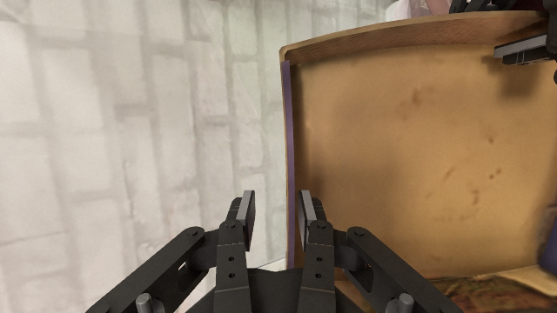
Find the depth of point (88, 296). The depth is 35.7 cm.
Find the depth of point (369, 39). The depth is 17.3 cm.
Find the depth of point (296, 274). The depth is 11.1 cm.
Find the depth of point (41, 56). The depth is 30.4 cm.
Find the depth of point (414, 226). The depth is 23.5 cm.
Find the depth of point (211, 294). The depth is 10.2 cm.
